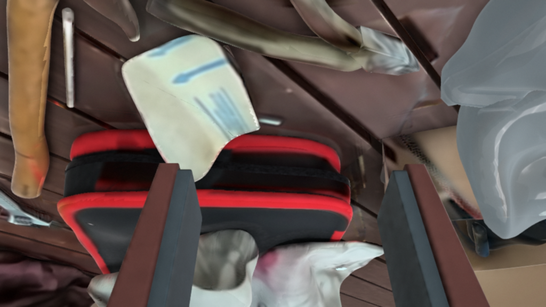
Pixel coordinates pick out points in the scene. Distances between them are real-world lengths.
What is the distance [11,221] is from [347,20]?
0.407 meters

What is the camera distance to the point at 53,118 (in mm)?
301

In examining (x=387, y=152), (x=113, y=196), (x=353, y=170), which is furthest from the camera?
(x=353, y=170)

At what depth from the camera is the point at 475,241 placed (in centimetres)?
37.3

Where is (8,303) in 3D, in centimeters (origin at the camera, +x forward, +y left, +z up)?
(52.1, 34.4, -19.5)

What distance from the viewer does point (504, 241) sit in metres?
0.359

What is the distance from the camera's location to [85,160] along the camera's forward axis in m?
0.291

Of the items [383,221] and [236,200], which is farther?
[236,200]

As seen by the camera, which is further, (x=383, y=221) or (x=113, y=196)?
(x=113, y=196)

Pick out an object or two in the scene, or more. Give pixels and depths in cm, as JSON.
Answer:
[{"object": "white curved sheet", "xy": [184, 98], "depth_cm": 26.8}, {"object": "thin whitish rod", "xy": [70, 41], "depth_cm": 23.3}, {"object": "hammer", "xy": [26, 97], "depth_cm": 25.5}, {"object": "pliers", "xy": [213, 22], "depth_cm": 20.7}]

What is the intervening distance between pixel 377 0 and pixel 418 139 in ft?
0.401

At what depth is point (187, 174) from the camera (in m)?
0.088

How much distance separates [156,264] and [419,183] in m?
0.055

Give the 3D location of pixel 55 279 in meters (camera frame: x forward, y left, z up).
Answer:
(0.565, 0.307, -0.177)

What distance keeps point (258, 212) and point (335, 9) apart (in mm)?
151

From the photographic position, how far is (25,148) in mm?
304

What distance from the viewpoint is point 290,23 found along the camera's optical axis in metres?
0.230

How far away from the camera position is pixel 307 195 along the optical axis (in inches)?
11.52
